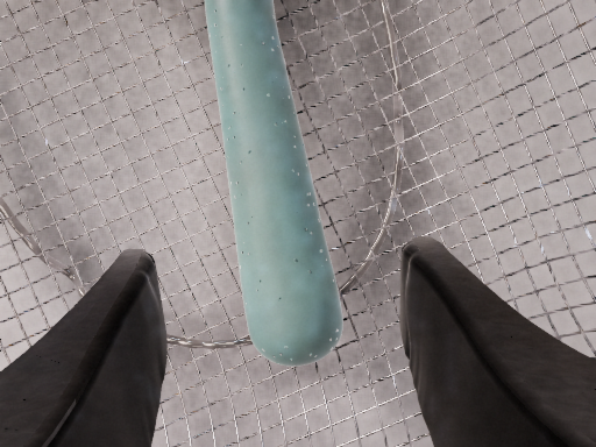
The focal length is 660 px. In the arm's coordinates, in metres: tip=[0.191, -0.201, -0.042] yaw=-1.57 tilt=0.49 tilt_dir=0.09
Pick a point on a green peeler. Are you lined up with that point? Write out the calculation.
Green peeler: at (286, 217)
Spot straight below the gripper: (285, 266)
Error right in the image ~ 0.000 m
Error up in the image ~ 0.012 m
Image right, in the arm's axes = (cos(yaw), sin(yaw)) = (cos(-1.57), sin(-1.57)) = (0.001, -1.000)
Image up, in the arm's axes = (-sin(yaw), cos(yaw)) = (1.000, 0.001)
Move = error right * image right + error up * image up = 0.000 * (0.001, -1.000) + 0.012 * (1.000, 0.001) = (0.012, 0.000) m
Goal = tip + move = (0.191, -0.201) + (0.012, 0.000) = (0.203, -0.201) m
Length of the move = sqrt(0.012**2 + 0.000**2) = 0.012 m
Lined up (within 0.02 m)? 0.012 < 0.02, so yes
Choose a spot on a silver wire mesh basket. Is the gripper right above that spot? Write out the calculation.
Silver wire mesh basket: at (387, 19)
Spot straight below the gripper: (285, 266)
Error right in the image ~ 0.029 m
Error up in the image ~ 0.063 m
Image right, in the arm's axes = (cos(yaw), sin(yaw)) = (cos(-1.57), sin(-1.57)) = (0.001, -1.000)
Image up, in the arm's axes = (-sin(yaw), cos(yaw)) = (1.000, 0.001)
Move = error right * image right + error up * image up = 0.029 * (0.001, -1.000) + 0.063 * (1.000, 0.001) = (0.063, -0.029) m
Goal = tip + move = (0.191, -0.201) + (0.063, -0.029) = (0.254, -0.230) m
Length of the move = sqrt(0.063**2 + (-0.029)**2) = 0.069 m
Lined up (within 0.02 m)? 0.069 >= 0.02, so no
